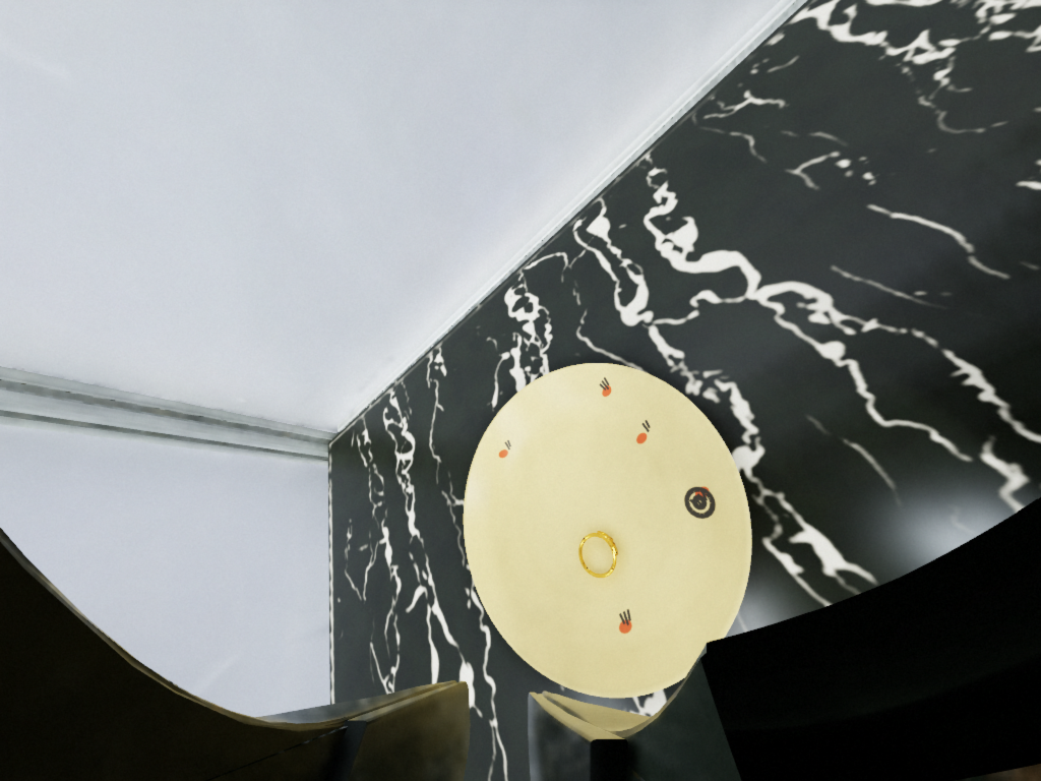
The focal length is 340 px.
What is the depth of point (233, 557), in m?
0.311
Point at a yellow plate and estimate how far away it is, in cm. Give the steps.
Position in the image: (563, 622)
Endpoints: (501, 634), (711, 424)
Size in pixels = √((711 - 501)² + (634 - 424)²) = 297 px
Real size ≈ 14.6 cm
Distance from the camera = focal length × real size / size in pixels = 340 × 14.6 / 297 = 16.7 cm
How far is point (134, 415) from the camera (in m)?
0.288
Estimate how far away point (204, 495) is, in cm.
32.1
